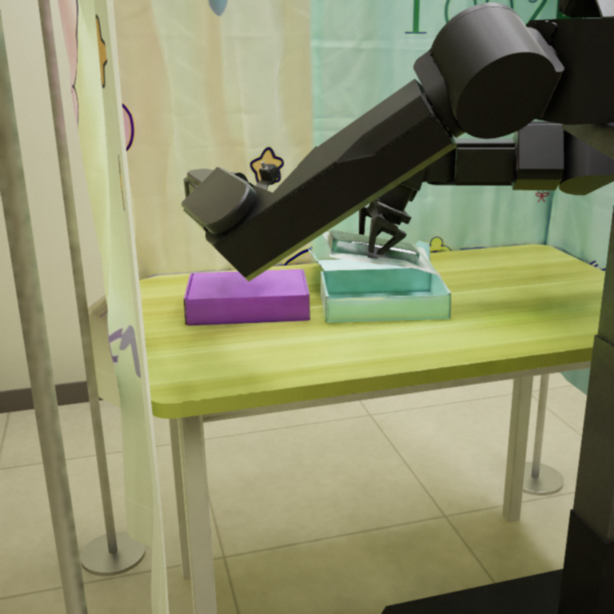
**Need depth of the purple mailer box located at (265, 295) from the camera. A rough figure will do. Don't use digits.**
One hundred thirty-four centimetres

**The purple mailer box located at (265, 295) and the spot at pixel (385, 308): distance? A rough figure will do. Don't use digits.**
Twenty-two centimetres

**Estimate the real-world distance between the spot at pixel (89, 482) and the spot at pixel (98, 547). A rough figure will do. Don't use digits.**
Thirty-three centimetres

**Tell me the distance between the camera and the spot at pixel (98, 547). A rough figure will do. Don't use digits.**
One hundred ninety-one centimetres

